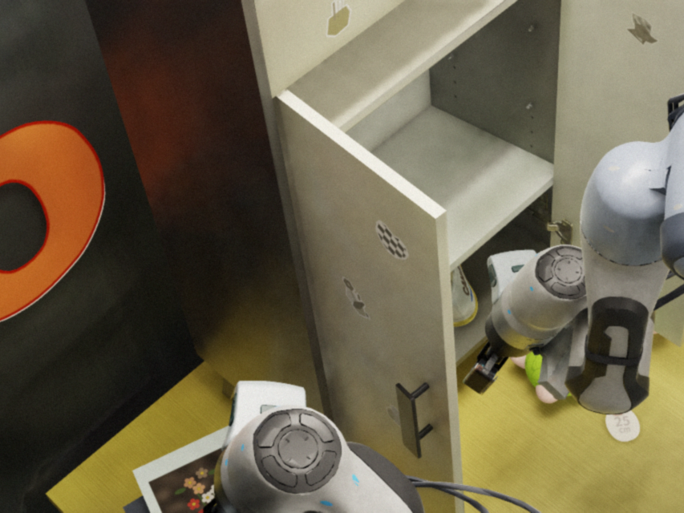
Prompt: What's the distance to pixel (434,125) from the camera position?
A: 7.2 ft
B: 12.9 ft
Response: A

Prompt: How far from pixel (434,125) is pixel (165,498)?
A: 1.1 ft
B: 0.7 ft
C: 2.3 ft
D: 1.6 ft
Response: C

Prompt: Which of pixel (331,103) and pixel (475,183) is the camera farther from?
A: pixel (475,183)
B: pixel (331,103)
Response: A

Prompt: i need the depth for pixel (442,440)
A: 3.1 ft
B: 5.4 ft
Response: B

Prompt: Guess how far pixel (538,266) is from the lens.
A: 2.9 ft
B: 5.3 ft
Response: B

